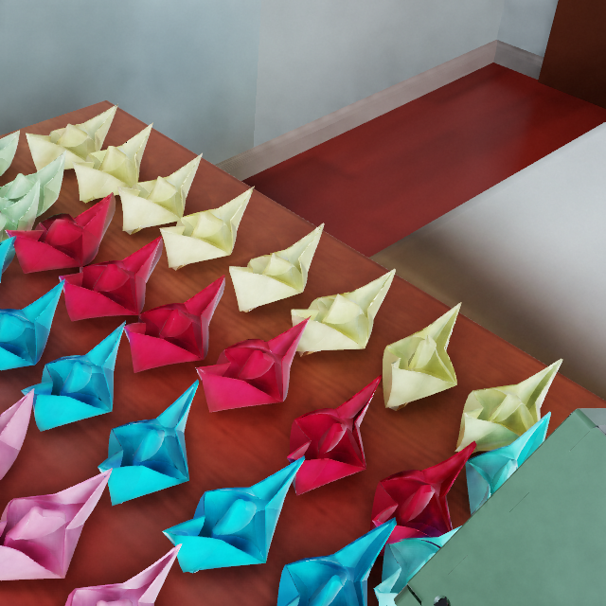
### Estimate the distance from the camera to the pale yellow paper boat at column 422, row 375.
Approximately 498 mm.

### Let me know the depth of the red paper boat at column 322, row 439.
Approximately 462 mm.

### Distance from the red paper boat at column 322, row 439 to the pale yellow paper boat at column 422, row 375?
Approximately 71 mm.

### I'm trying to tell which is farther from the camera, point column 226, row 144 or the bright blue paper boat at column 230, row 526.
Point column 226, row 144.

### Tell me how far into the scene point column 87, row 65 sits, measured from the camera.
Approximately 1667 mm.

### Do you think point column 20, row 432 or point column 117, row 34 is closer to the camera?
Point column 20, row 432.

